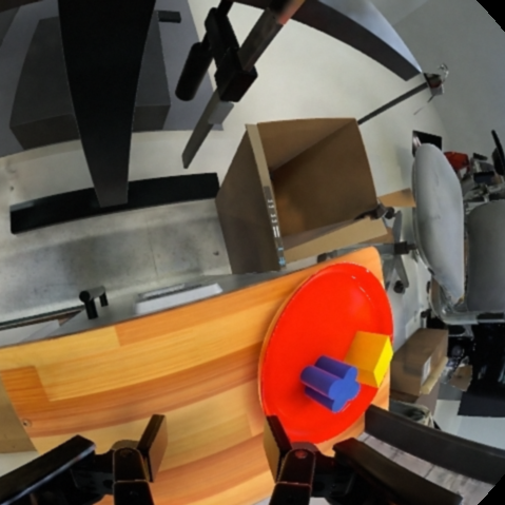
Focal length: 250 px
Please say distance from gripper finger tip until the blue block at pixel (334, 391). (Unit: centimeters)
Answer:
10.5
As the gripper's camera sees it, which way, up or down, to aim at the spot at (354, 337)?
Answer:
up
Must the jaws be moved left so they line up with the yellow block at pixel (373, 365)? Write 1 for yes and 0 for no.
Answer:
0
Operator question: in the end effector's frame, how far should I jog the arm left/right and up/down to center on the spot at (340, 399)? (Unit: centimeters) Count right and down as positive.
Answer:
10.2, 1.5
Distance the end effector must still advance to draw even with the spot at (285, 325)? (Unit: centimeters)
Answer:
7.4
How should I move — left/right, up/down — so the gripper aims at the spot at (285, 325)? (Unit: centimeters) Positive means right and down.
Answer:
5.7, -4.9
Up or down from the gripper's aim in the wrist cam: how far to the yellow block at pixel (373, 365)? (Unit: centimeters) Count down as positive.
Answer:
-0.4
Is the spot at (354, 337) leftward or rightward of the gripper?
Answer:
right
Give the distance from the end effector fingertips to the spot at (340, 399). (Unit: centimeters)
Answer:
11.4
